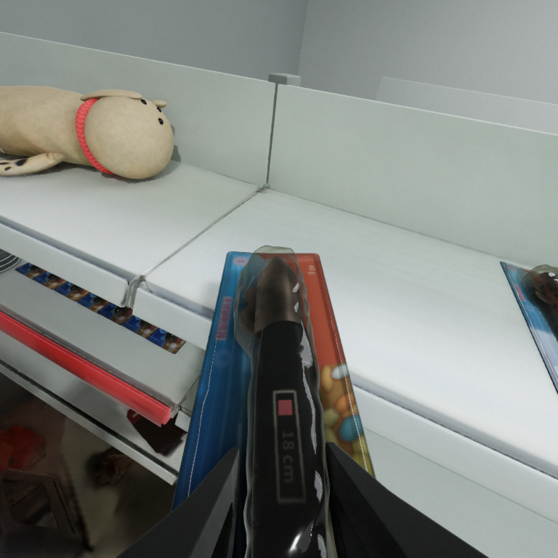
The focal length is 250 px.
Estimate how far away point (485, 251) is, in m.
0.37
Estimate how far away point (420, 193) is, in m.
0.36
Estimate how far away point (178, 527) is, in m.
0.05
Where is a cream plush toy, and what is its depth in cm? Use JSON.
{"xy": [22, 127], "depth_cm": 35.7}
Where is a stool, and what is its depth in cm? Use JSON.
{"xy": [11, 538], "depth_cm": 72.9}
